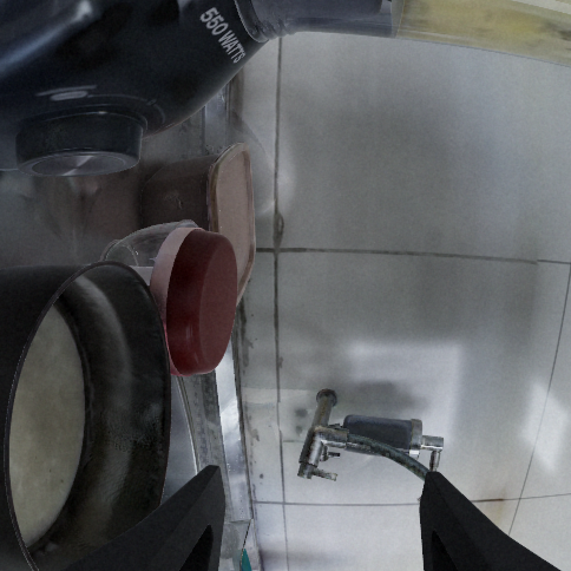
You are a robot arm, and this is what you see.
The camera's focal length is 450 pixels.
**Report the distance the dark pot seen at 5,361 lies ahead of the fingertips along the gripper's heading.
a: 0.8 inches
b: 3.5 inches
c: 1.7 inches**
c

**Tell me the horizontal and vertical moves to align the end effector with the dark pot.
a: 4.9 inches to the right, then 0.5 inches up
b: 4.9 inches to the left, then 0.5 inches up**
b

**Robot, how far forward along the tool axis is the round lid seen at 205,268 from your fingertips?
a: 18.4 inches
b: 8.5 inches**
b

**For alignment with the round lid seen at 205,268, would you move the gripper left or right?
a: left
b: right**
a

